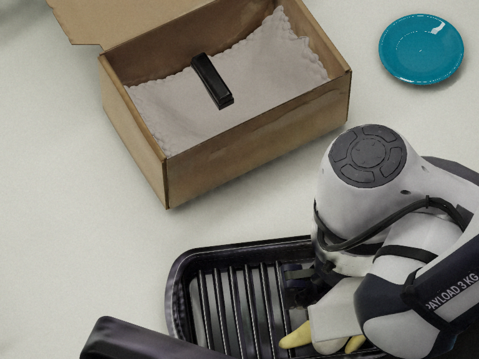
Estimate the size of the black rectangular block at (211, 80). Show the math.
True size ≈ 6.9 cm
Opposite edges: (195, 56), (228, 106)
Size in the image = sqrt((228 - 195)^2 + (106 - 56)^2) = 60 px
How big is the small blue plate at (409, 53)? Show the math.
True size ≈ 9.9 cm
Opposite edges: (378, 49), (463, 49)
Size in the image = 463 - 378 = 85 px
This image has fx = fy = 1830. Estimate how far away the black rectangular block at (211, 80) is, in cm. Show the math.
Distance from the camera = focal length * true size / size in the image = 1830 * 6.9 / 60 = 210.4 cm
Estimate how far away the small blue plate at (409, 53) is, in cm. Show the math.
Distance from the camera = focal length * true size / size in the image = 1830 * 9.9 / 85 = 213.1 cm
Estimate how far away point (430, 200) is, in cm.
162.8
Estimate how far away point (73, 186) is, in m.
2.063
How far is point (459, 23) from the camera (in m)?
2.172
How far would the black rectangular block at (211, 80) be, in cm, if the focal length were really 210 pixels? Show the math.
Distance from the camera = focal length * true size / size in the image = 210 * 6.9 / 60 = 24.1 cm
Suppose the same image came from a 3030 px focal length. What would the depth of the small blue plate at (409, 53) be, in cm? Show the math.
Distance from the camera = focal length * true size / size in the image = 3030 * 9.9 / 85 = 352.9 cm
